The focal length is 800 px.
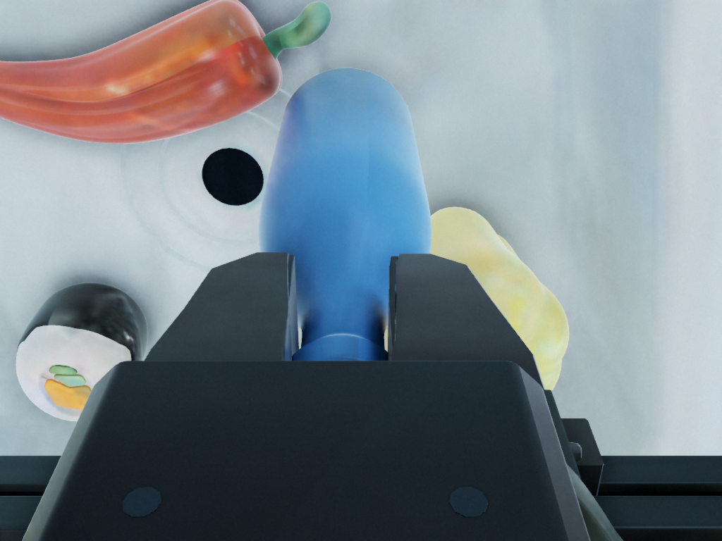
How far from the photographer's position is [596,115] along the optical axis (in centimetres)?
19.1

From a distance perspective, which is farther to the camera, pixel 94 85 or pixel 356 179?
pixel 94 85

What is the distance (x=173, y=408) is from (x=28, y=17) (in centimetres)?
18.8

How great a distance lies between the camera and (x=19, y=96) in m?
0.20

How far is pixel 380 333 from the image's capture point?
0.373ft

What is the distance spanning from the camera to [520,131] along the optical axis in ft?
0.72

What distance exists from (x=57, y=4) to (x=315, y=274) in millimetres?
125

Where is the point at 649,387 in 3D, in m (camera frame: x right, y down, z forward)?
(0.070, 0.029, 0.194)

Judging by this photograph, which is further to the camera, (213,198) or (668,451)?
(213,198)

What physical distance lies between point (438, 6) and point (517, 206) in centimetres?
6.1

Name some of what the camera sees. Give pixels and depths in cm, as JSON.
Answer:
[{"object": "red pepper", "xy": [201, 46], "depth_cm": 17.8}]

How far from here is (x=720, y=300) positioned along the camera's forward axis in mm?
178

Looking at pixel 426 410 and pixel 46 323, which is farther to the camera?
pixel 46 323

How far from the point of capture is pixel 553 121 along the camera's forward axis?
21.6 centimetres

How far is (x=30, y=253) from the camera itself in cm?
23.6

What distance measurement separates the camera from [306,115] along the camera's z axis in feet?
0.54

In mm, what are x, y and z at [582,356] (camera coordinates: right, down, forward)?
(67, 26, 239)

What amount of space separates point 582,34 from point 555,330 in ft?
0.23
